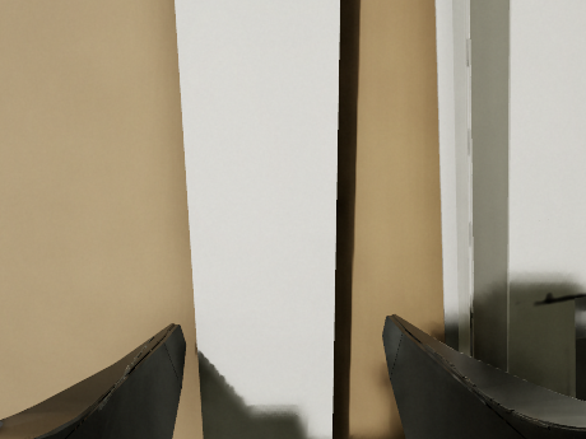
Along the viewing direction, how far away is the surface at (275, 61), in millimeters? About 123 millimeters.
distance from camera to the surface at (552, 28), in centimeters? It's about 8.9 centimeters away.
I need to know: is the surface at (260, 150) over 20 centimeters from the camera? No
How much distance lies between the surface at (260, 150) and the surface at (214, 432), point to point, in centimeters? Around 8.8 centimeters.
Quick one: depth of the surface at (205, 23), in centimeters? 11.9 centimeters from the camera.
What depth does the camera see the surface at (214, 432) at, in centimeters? It's roughly 14.9 centimeters from the lens.
